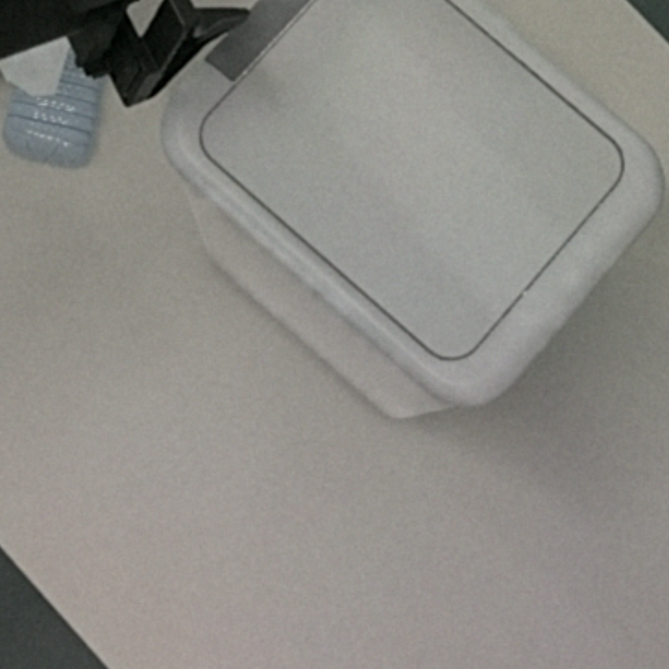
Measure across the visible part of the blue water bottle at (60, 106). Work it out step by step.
Physical span: about 6.3 cm
Edge pixels: (11, 95), (99, 116)
Span in the image = sqrt((99 - 11)^2 + (116 - 95)^2) = 90 px
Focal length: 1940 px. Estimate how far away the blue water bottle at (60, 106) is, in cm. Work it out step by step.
Depth = focal length * physical span / span in the image = 1940 * 6.3 / 90 = 135.8 cm
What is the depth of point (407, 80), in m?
1.068
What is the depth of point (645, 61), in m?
1.446
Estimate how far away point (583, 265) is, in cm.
105.3
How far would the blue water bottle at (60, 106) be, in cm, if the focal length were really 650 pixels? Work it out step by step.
Depth = focal length * physical span / span in the image = 650 * 6.3 / 90 = 45.5 cm
